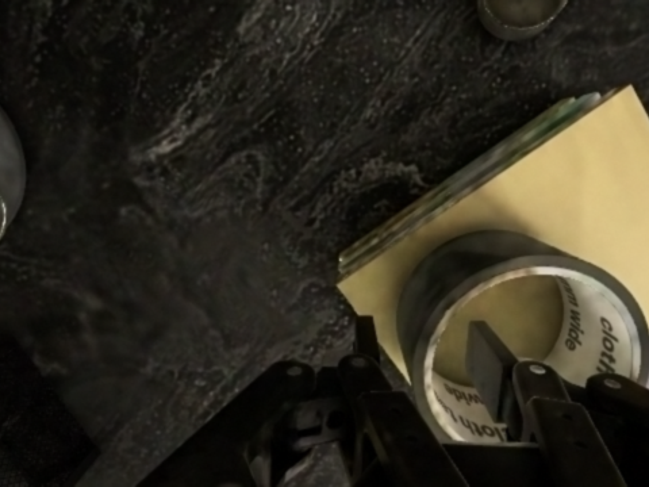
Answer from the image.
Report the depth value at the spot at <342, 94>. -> About 23.5 centimetres.
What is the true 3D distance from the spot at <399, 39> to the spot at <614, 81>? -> About 12.4 centimetres.
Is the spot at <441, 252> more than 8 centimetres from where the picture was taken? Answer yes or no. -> Yes.
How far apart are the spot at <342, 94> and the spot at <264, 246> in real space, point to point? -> About 10.1 centimetres.
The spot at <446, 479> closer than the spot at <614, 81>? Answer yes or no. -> Yes.
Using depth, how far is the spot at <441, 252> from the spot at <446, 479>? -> About 11.9 centimetres.
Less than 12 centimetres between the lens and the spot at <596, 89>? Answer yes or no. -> No.
